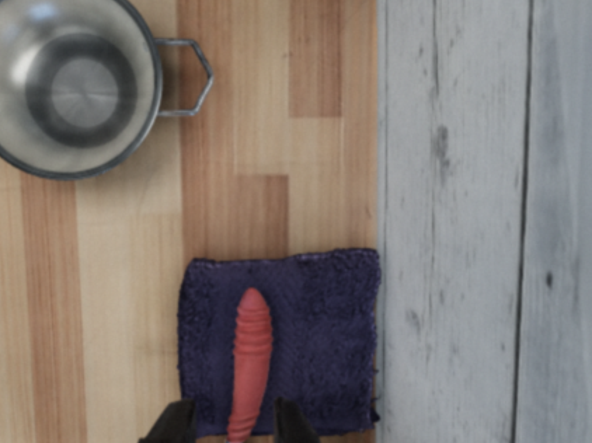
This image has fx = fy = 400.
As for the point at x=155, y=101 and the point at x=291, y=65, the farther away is the point at x=291, y=65.
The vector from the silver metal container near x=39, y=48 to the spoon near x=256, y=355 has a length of 8in.
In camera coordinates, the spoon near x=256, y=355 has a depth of 8in.
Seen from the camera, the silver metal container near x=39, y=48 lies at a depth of 8in.
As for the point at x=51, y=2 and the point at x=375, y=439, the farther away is the point at x=375, y=439.
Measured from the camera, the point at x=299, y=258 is 9in away.
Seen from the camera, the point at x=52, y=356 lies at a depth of 8in.
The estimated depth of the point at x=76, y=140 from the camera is 8in.
